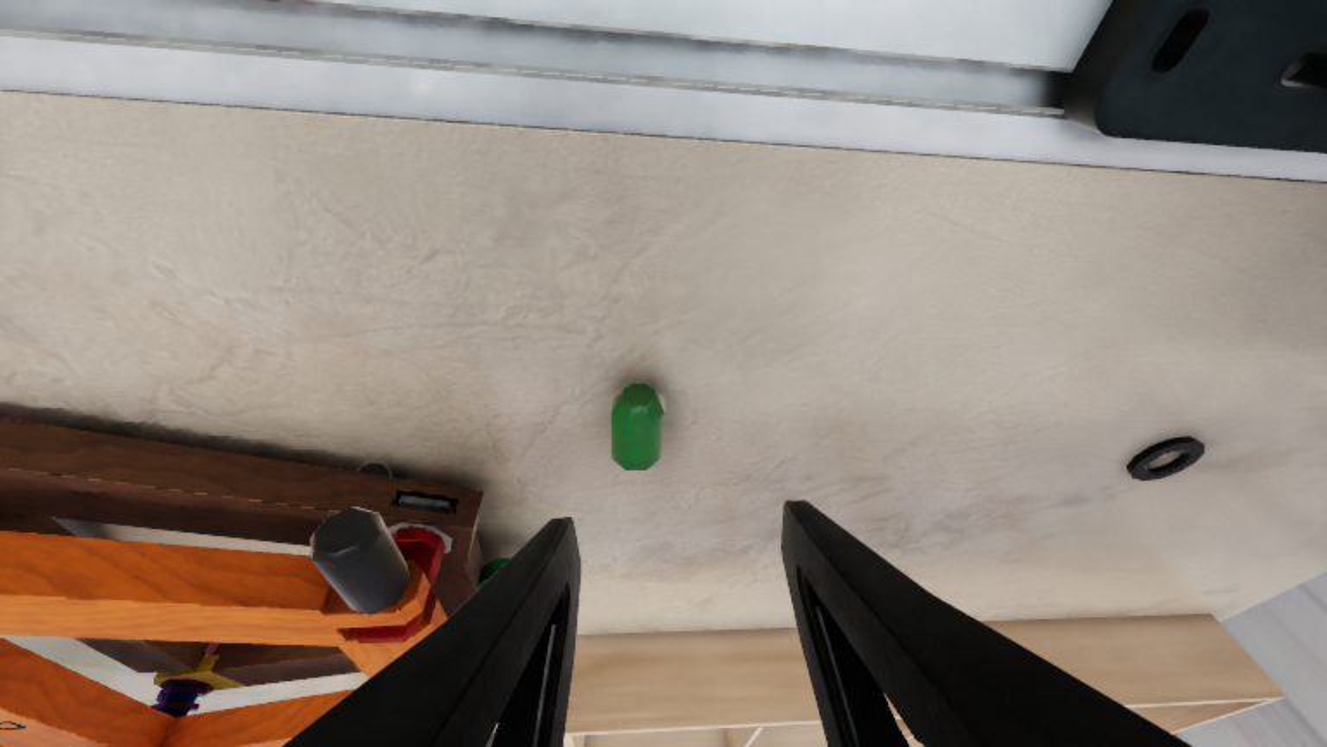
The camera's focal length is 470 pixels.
(1) How much distance lies between the spring near column 201, row 687 and the cap near column 648, row 415, point to point? No need to be exact. Tell me briefly.
Solution: Estimated: 30 cm.
(2) How far does the spring near column 201, row 687 lie from the point of view of this shot? No need to be exact. Answer in a sentence.
Solution: The spring near column 201, row 687 sits about 24 cm away.
(3) Tell me the distance between the camera and the washer near column 1194, row 448. No need to be exact. Answer in a sentence.
Solution: The washer near column 1194, row 448 sits about 19 cm away.
